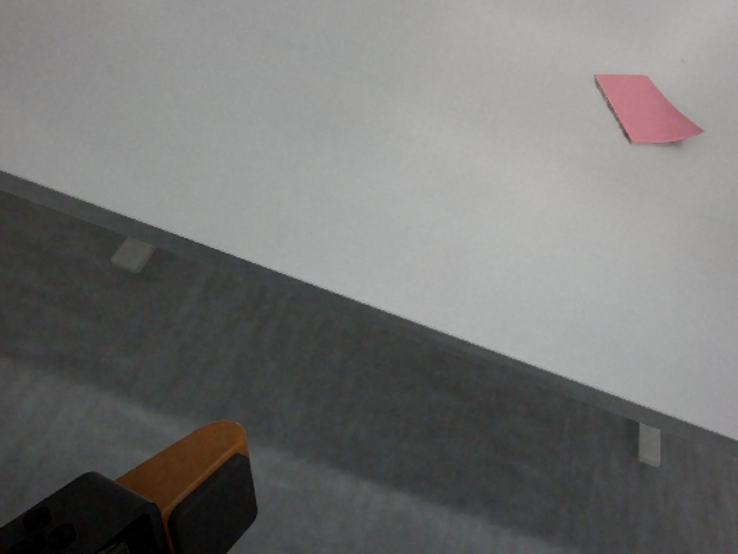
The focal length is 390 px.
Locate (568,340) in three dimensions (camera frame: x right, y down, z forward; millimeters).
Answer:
(98, 31, 183)

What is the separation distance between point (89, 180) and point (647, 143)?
1.068 feet

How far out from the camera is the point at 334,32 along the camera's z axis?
245 mm

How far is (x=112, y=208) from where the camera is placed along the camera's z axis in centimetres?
17.5

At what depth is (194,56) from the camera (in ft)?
0.715

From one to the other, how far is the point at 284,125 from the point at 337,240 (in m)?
0.074

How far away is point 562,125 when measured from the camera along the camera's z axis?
0.245 metres

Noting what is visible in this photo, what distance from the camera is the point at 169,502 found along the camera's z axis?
0.086 meters

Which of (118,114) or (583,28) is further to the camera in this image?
(583,28)

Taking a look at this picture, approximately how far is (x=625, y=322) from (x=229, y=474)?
0.194 meters

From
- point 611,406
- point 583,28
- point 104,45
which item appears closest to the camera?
point 611,406

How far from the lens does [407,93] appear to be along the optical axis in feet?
0.767

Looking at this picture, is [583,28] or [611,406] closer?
[611,406]

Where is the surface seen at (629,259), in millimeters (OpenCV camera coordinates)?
(147, -10, 209)

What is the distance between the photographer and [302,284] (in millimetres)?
178

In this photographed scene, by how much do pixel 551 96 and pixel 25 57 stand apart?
0.299 meters

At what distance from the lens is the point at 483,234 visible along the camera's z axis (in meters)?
0.200

